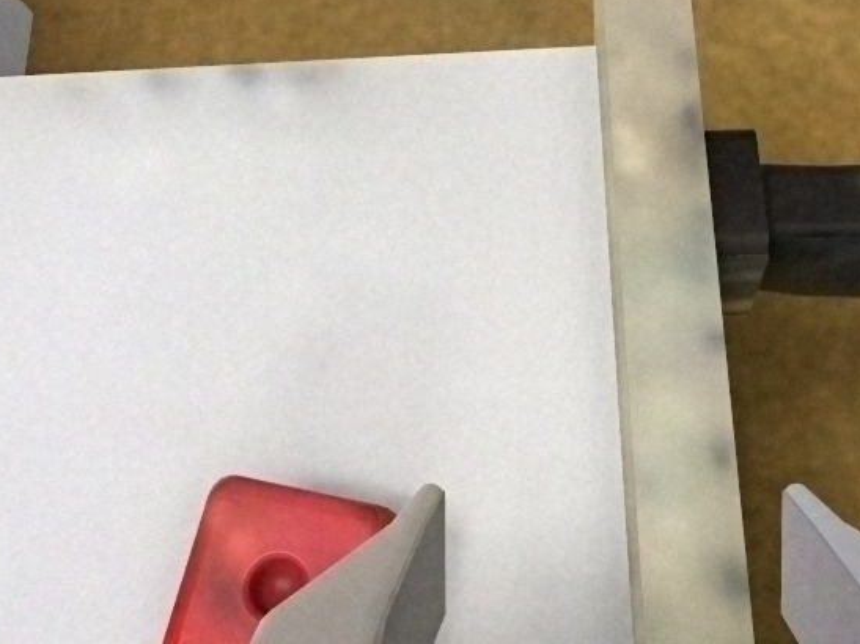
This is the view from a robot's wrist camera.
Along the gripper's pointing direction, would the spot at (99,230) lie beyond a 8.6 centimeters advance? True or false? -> true
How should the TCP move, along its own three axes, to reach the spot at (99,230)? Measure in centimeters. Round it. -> left 11 centimeters / up 3 centimeters / forward 13 centimeters
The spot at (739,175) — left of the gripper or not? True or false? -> false
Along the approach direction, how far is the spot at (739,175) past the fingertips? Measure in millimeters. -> 62 millimeters
